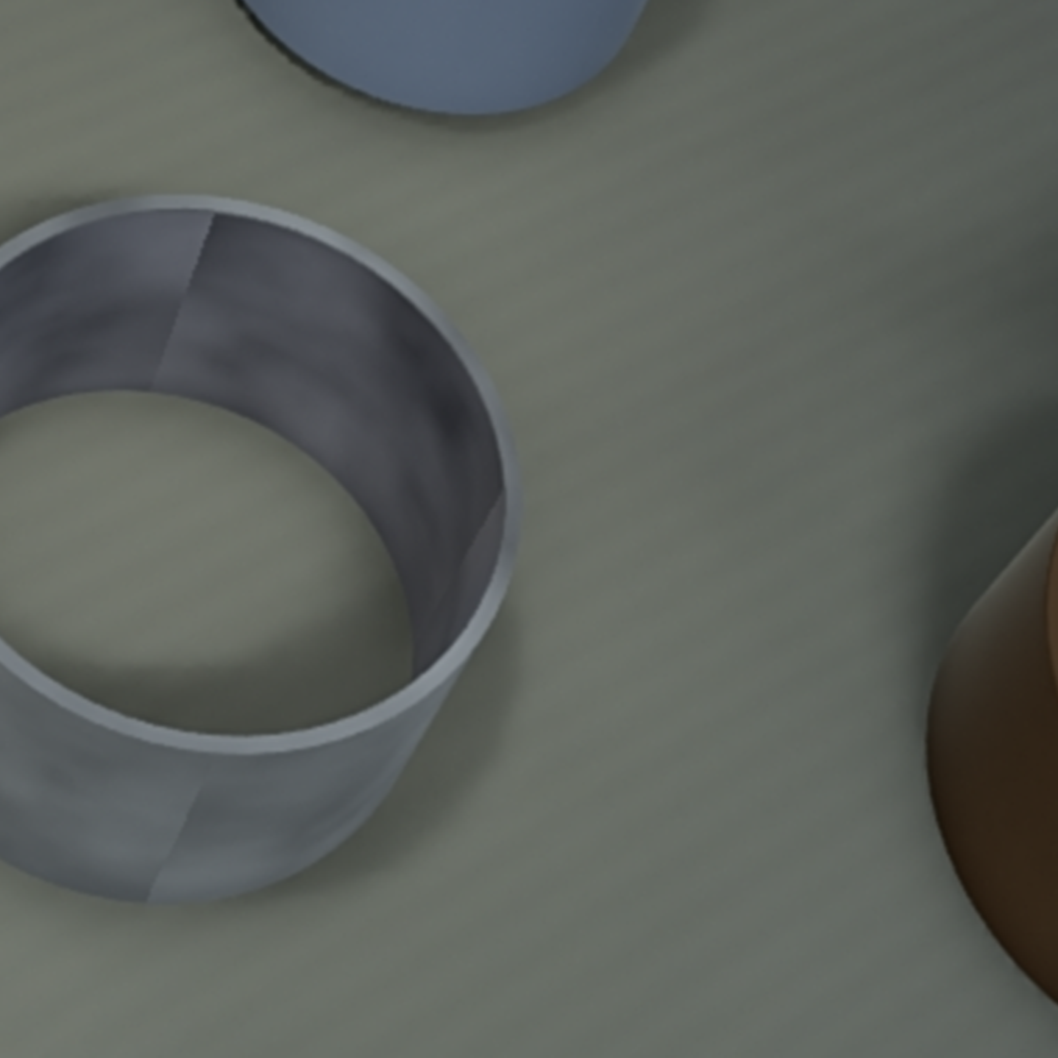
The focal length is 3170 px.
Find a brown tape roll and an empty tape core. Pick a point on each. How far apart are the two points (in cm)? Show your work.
Brown tape roll: at (1037, 870), depth: about 43.2 cm
Empty tape core: at (382, 407), depth: about 44.0 cm
Offset in the image plane: about 10.9 cm
Depth offset = 44.0 - 43.2 = 0.8 cm
Distance = sqrt(offset in the image plane^2 + depth offset^2) = sqrt(10.9^2 + 0.8^2) = 10.9 cm
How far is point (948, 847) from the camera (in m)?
0.451
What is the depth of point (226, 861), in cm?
40.9
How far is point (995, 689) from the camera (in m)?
0.439
